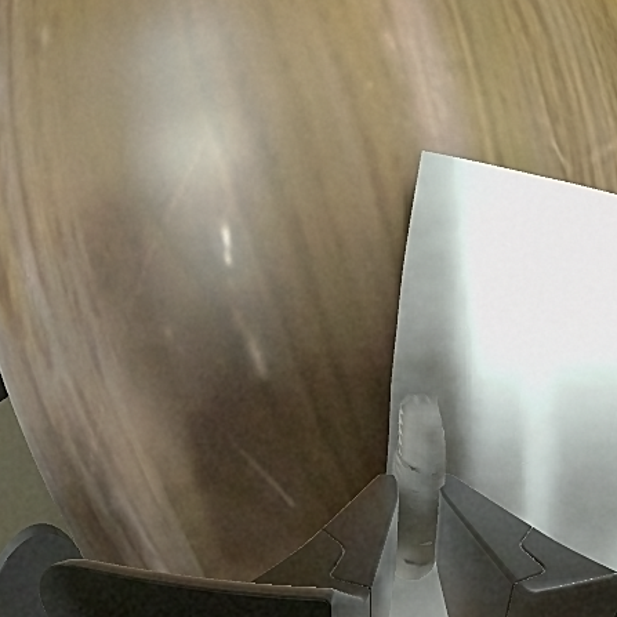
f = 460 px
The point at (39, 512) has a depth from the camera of 95 centimeters.
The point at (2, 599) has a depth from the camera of 35 centimeters.
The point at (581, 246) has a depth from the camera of 10 centimeters.
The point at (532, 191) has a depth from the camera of 10 centimeters.
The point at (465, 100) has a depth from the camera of 10 centimeters.
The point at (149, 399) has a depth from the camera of 10 centimeters.
